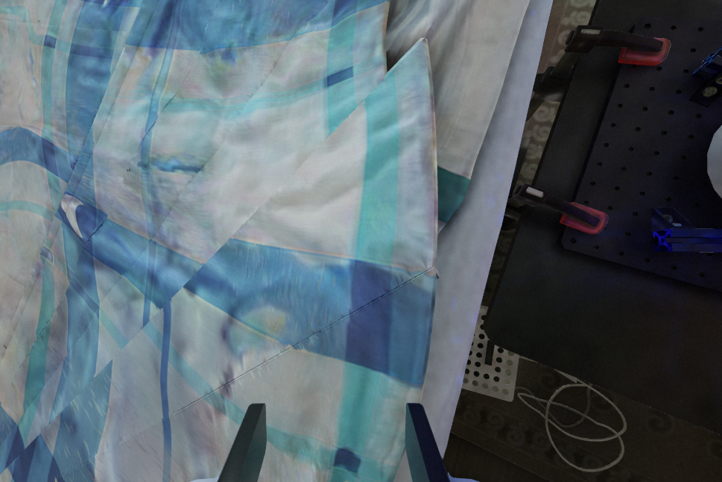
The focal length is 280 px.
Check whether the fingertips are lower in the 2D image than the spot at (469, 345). yes
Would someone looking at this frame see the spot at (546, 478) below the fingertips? yes
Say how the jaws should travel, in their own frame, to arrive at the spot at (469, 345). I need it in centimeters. 10.8 right, 3.4 down, 10.8 forward
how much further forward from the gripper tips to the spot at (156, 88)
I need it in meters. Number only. 0.179
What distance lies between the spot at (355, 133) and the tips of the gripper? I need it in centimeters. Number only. 15.4
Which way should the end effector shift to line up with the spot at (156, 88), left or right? left
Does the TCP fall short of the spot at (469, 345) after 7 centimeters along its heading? yes
